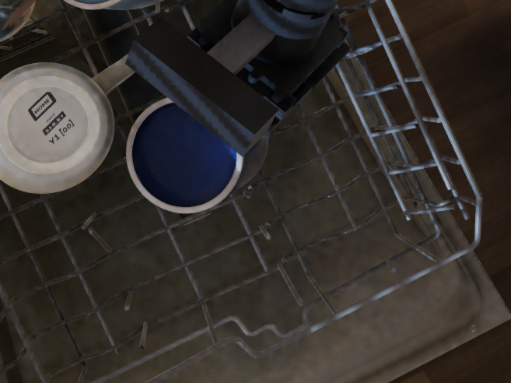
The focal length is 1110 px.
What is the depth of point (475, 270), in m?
0.976
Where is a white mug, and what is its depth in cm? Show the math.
Pixel: (62, 130)
Edge pixels: (67, 65), (67, 189)
Size in the image = 189 − 65 = 124 px
True size ≈ 9.0 cm
Distance = focal length × true size ÷ size in the image = 1110 × 9.0 ÷ 124 = 80.6 cm
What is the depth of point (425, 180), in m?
1.040
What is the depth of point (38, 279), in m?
1.027
